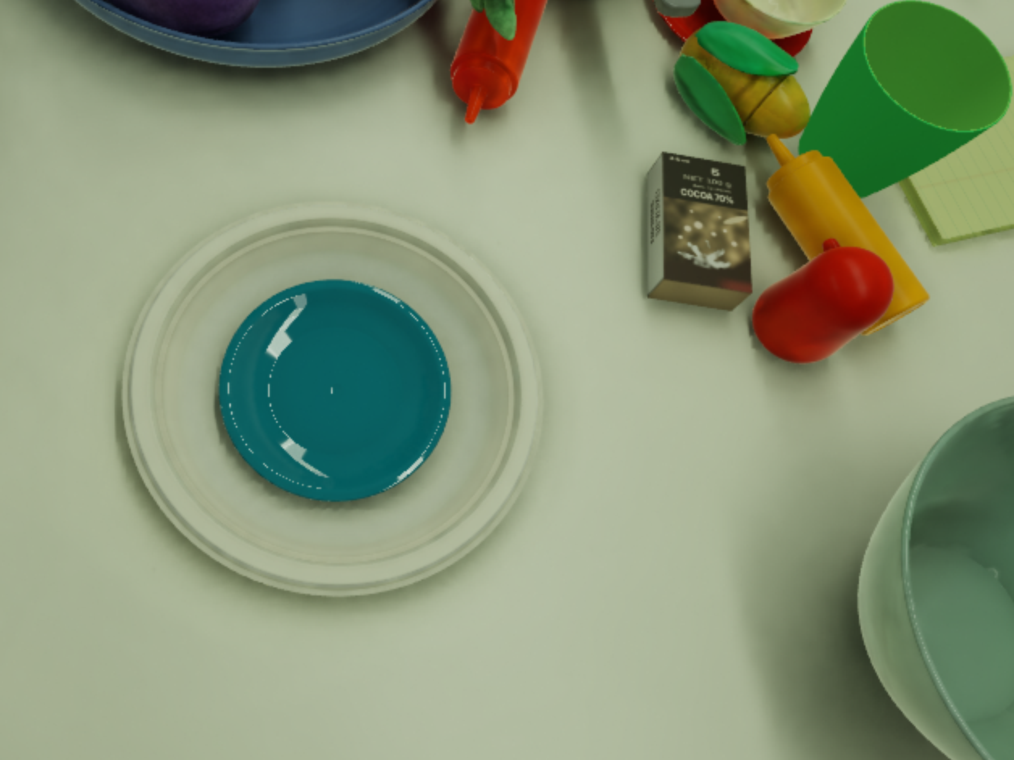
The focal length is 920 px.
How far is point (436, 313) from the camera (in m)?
0.43
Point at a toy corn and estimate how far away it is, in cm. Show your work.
Location: (717, 65)
Edges: (684, 42), (801, 130)
Apparent size = √((801 - 684)² + (130 - 42)²) = 146 px
Physical size ≈ 7.7 cm
Depth = focal length · physical size / apparent size = 920 · 7.7 / 146 = 48.5 cm
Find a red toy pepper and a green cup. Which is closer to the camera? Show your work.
Red toy pepper: pixel (817, 313), depth ≈ 41.5 cm
Green cup: pixel (937, 94), depth ≈ 47.6 cm
Depths: 41.5 < 47.6
Answer: red toy pepper
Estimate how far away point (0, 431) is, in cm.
37.6
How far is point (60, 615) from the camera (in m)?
0.35
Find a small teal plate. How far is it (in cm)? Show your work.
Location: (299, 394)
Edges: (253, 310), (414, 470)
Apparent size = √((414 - 253)² + (470 - 310)²) = 227 px
Physical size ≈ 9.9 cm
Depth = focal length · physical size / apparent size = 920 · 9.9 / 227 = 40.1 cm
